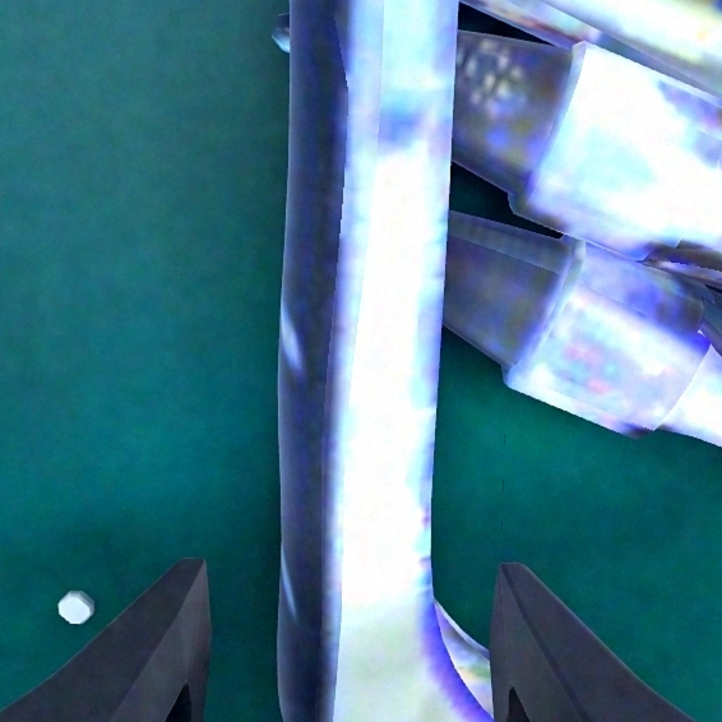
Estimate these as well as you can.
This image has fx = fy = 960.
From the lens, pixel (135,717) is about 8.2 cm away.
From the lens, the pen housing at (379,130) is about 9.0 cm away.
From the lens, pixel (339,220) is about 9.3 cm away.
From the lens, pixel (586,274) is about 11.1 cm away.
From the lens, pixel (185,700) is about 10.4 cm away.
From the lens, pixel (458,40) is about 10.9 cm away.
